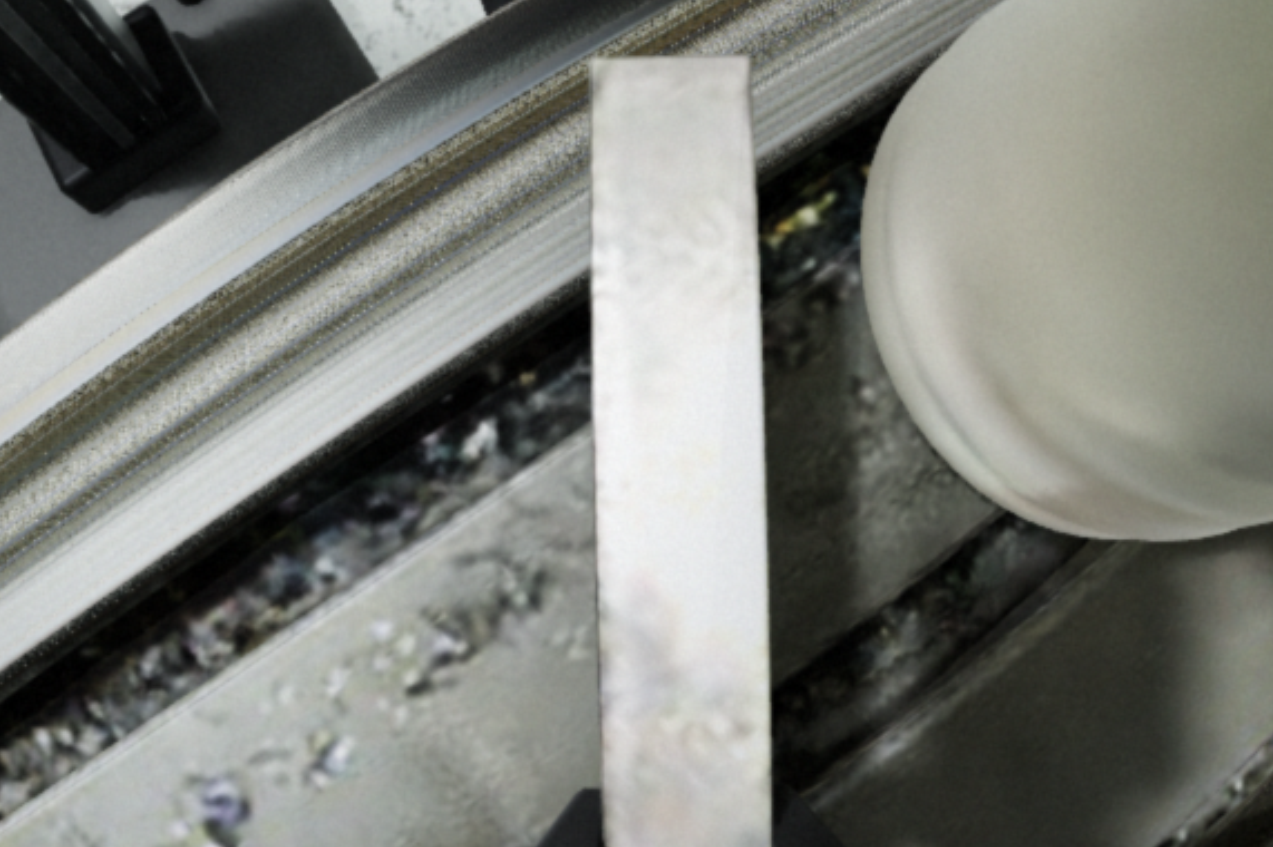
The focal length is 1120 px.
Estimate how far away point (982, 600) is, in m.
0.168
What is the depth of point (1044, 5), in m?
0.120
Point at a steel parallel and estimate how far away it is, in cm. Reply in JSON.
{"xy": [705, 235], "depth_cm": 9.7}
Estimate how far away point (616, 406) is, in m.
0.094
